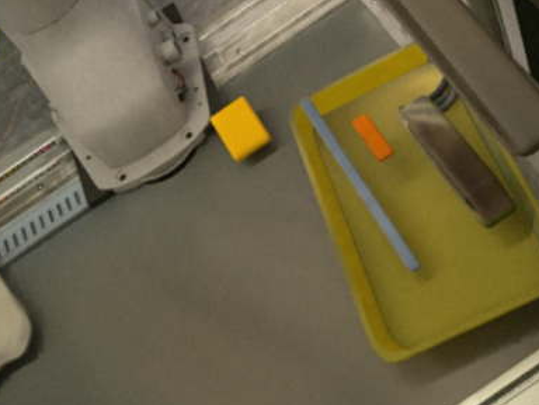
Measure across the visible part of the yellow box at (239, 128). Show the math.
True size ≈ 4.0 cm
Endpoints: (223, 140), (258, 117)
Size in pixels = √((258 - 223)² + (140 - 117)²) = 42 px
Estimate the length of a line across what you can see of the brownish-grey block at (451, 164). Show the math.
True size ≈ 3.3 cm
Endpoints: (440, 174), (472, 148)
Size in pixels = √((472 - 440)² + (174 - 148)²) = 41 px
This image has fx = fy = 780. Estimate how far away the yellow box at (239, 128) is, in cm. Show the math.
Depth = focal length × true size / size in pixels = 780 × 4.0 / 42 = 74.3 cm
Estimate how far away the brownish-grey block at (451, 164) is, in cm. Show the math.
Depth = focal length × true size / size in pixels = 780 × 3.3 / 41 = 62.8 cm
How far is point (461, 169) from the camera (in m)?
0.59
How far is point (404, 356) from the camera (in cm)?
56.4
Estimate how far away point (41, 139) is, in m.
0.87
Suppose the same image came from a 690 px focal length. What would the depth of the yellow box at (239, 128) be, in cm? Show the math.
Depth = focal length × true size / size in pixels = 690 × 4.0 / 42 = 65.7 cm
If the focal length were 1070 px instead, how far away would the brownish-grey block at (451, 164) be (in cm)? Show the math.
Depth = focal length × true size / size in pixels = 1070 × 3.3 / 41 = 86.1 cm
